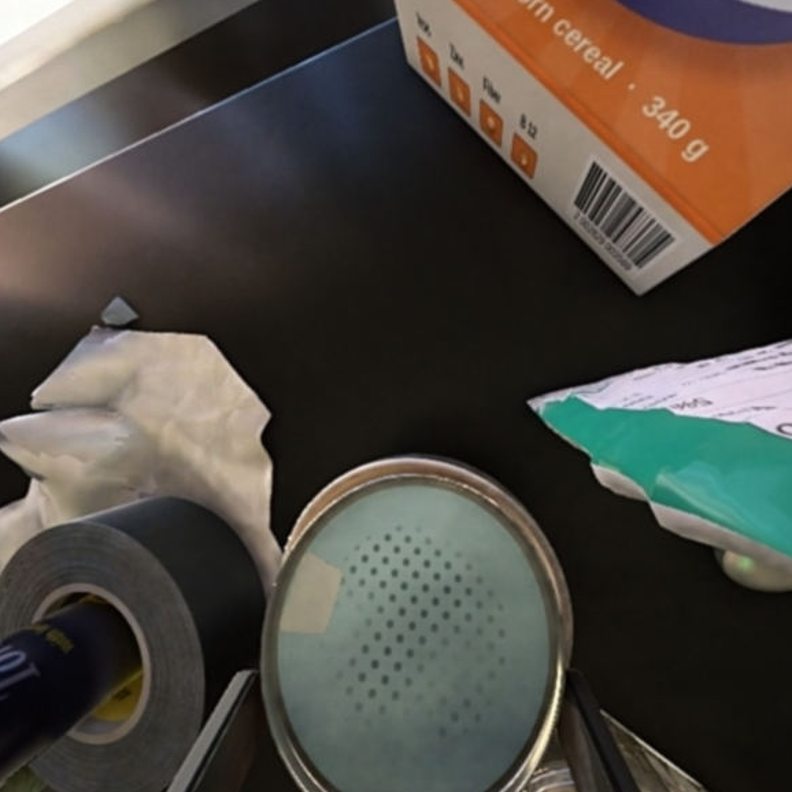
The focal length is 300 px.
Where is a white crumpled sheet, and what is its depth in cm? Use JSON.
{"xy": [180, 388], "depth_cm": 21.8}
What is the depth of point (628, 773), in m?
0.07
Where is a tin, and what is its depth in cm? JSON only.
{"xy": [358, 704], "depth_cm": 8.3}
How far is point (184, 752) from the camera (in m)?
0.16
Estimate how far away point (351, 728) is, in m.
0.08
